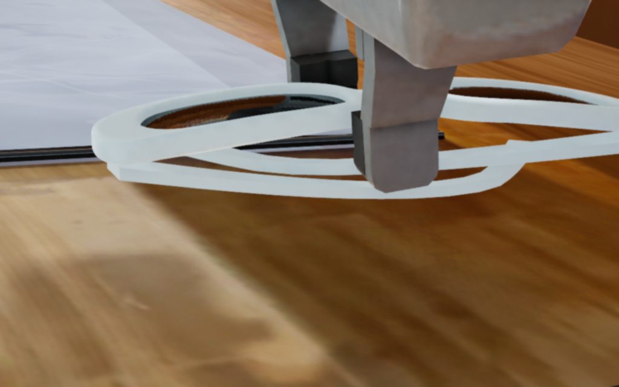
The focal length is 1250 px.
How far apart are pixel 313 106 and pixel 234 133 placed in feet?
0.090

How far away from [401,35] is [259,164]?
108mm

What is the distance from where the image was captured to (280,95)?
342 millimetres

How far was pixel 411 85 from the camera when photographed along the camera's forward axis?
0.294m

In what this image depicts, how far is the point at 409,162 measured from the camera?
309 mm

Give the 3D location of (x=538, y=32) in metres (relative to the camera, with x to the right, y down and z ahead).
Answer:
(0.044, -0.031, 0.238)

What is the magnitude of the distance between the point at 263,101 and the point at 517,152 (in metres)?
0.072

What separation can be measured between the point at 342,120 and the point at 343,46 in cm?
5.8

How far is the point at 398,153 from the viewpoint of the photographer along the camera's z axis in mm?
307

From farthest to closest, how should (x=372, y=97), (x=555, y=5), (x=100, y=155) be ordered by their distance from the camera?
(x=100, y=155) → (x=372, y=97) → (x=555, y=5)

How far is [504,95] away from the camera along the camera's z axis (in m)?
0.344

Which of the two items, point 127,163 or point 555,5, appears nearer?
point 555,5

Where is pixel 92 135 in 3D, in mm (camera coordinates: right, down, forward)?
(-56, -15, 324)

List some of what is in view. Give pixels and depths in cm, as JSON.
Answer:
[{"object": "white rectangular sunglasses", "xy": [240, 120], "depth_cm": 31.0}]

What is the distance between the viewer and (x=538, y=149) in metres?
0.345

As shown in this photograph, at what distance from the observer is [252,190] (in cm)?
32.4

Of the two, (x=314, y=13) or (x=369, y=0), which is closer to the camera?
(x=369, y=0)

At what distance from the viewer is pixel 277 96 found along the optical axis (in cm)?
33.9
